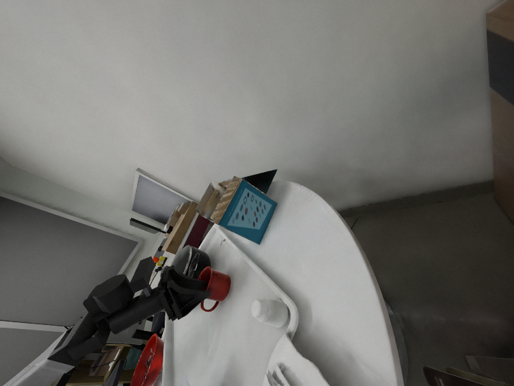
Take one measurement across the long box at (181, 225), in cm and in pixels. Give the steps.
Actual size ≈ 46.7 cm
Endpoints: (168, 251), (194, 201)
Apparent size = √((194 - 168)² + (251 - 201)²) = 56 px
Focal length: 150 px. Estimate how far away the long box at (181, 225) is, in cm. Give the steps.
Distance from the camera = focal length · actual size / apparent size = 150 · 46.7 / 56 = 125.1 cm
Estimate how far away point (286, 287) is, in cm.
35.1
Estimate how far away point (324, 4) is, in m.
0.37
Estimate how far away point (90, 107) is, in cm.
82.6
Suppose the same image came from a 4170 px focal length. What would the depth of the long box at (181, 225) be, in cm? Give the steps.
Distance from the camera = focal length · actual size / apparent size = 4170 · 46.7 / 56 = 3477.5 cm
